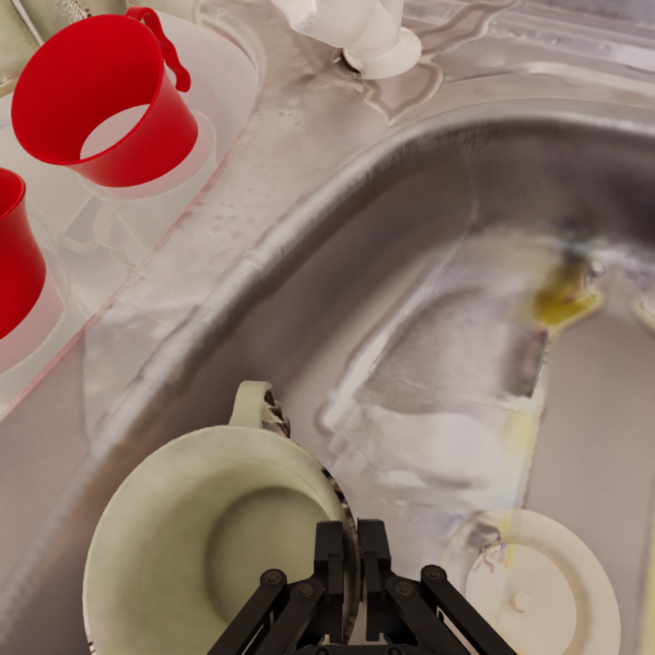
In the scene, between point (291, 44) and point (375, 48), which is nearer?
point (375, 48)

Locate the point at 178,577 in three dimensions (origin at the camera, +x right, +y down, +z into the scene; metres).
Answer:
(-0.061, 0.102, 0.197)

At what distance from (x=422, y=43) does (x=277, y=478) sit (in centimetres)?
26.3

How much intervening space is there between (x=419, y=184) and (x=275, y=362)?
13.4 cm

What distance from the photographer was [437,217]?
31.5 cm

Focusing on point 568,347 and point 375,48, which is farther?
point 568,347

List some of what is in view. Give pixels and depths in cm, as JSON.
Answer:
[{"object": "red mug", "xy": [128, 56], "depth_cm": 27.5}]

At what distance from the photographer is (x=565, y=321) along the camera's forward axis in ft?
1.022

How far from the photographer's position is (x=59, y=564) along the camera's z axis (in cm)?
17.3

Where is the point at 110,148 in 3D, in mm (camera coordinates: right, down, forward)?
(-105, -87, 234)

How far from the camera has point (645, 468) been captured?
0.265 meters

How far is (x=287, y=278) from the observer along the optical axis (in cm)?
24.7

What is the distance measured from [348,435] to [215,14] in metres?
0.300

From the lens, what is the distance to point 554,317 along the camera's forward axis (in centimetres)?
31.4

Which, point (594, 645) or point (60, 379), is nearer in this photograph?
point (60, 379)

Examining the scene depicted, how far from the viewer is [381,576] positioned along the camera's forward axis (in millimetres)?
139

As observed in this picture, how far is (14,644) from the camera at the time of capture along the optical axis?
0.162 meters

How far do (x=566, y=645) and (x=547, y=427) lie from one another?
10.7 cm
